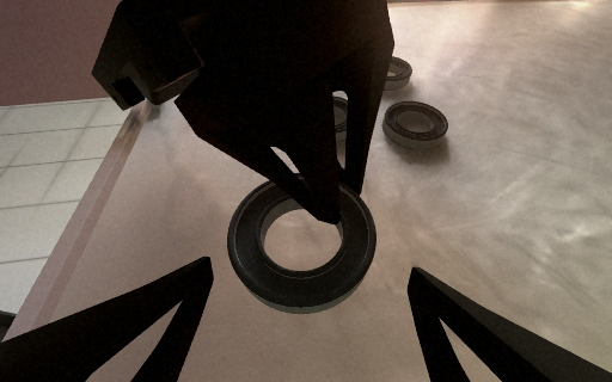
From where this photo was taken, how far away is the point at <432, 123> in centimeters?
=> 29.8
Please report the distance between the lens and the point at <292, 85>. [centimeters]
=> 6.2
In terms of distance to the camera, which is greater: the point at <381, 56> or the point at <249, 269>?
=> point at <249, 269>
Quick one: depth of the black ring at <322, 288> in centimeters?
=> 10.9
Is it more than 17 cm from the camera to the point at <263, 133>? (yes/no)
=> No.
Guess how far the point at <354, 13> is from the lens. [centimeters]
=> 7.9
